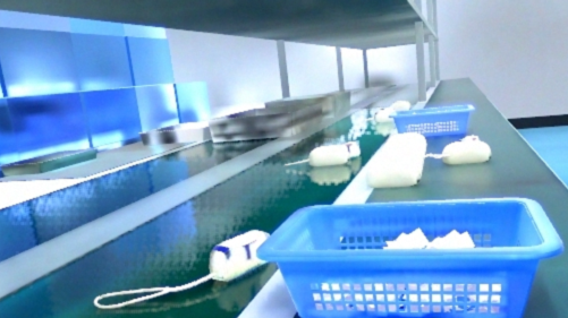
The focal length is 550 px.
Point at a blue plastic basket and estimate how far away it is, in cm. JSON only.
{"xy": [304, 243], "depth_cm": 53.3}
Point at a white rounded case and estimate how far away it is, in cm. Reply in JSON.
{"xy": [463, 149], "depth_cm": 108.9}
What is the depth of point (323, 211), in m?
0.569
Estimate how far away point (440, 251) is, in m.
0.398
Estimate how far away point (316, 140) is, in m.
1.766
